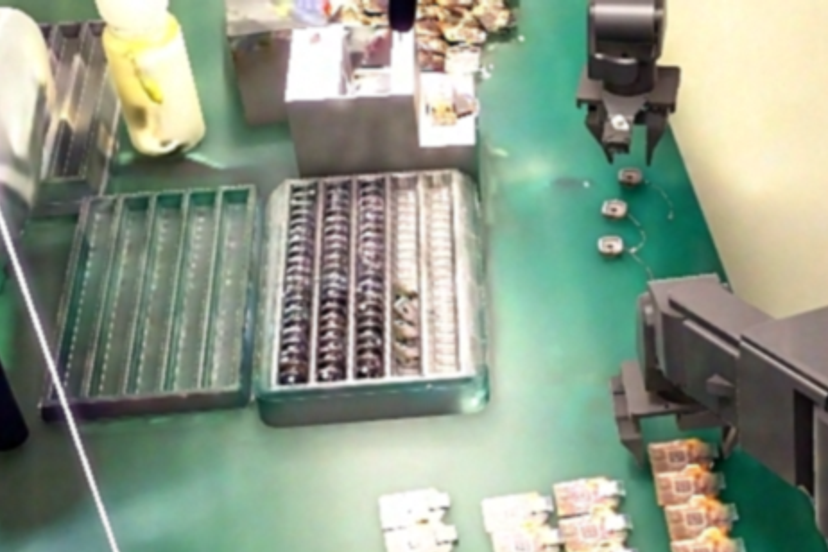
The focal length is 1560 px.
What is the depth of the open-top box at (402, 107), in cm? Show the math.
Actual span: about 20.5 cm
Opposite edges: (285, 94), (478, 116)
Span in pixels = sqrt((478 - 285)^2 + (116 - 94)^2) = 194 px
Distance from the camera = focal length * actual span / span in pixels = 1560 * 20.5 / 194 = 164.8 cm
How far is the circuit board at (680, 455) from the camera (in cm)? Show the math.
Actual span: about 6.1 cm
Opposite edges: (650, 458), (718, 453)
Span in pixels = sqrt((718 - 650)^2 + (458 - 453)^2) = 68 px
Distance from the camera = focal length * actual span / span in pixels = 1560 * 6.1 / 68 = 139.9 cm
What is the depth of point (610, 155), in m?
1.658
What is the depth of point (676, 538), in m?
1.354
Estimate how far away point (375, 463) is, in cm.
142.8
